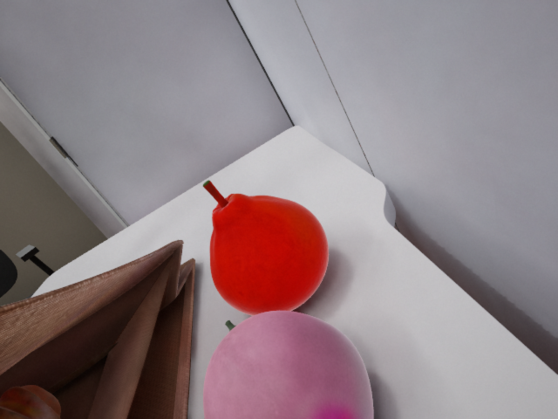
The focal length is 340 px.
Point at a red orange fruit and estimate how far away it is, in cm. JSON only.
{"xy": [250, 238], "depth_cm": 20.2}
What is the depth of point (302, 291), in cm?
20.6
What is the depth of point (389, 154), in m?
0.254
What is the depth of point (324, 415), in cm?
11.7
